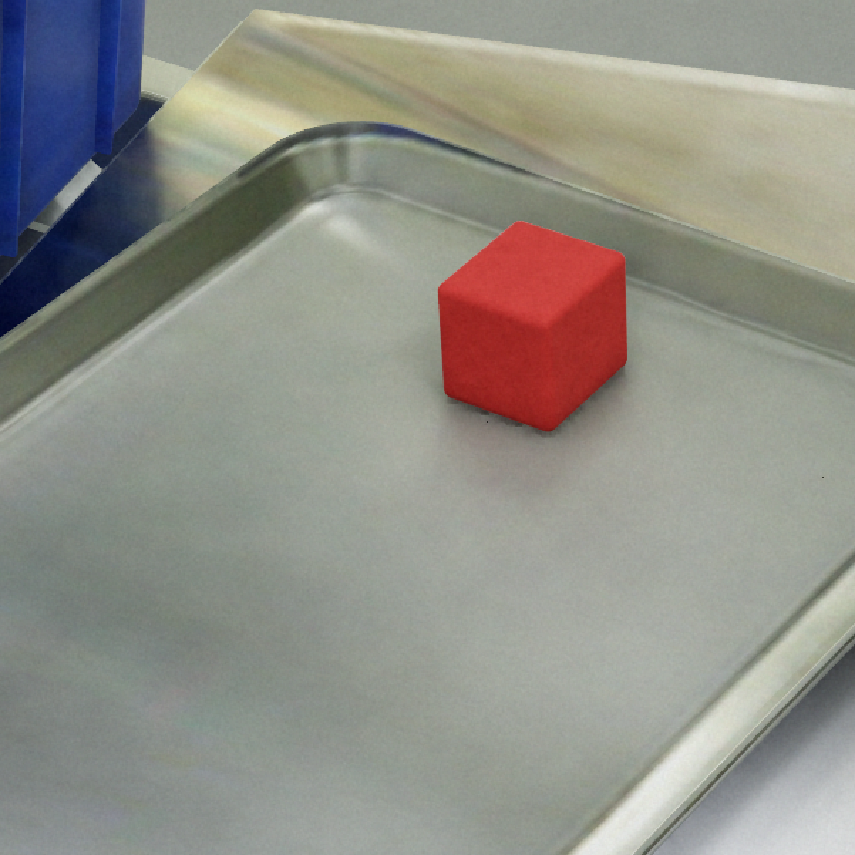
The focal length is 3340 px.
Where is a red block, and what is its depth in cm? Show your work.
Location: (544, 363)
Edge pixels: (502, 415), (562, 233)
Apparent size = sqrt((562 - 502)^2 + (415 - 233)^2) = 192 px
Real size ≈ 5.2 cm
Distance = focal length * real size / apparent size = 3340 * 5.2 / 192 = 90.5 cm
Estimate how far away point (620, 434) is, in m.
0.89
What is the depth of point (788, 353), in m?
0.92
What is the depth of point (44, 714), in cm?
81.2
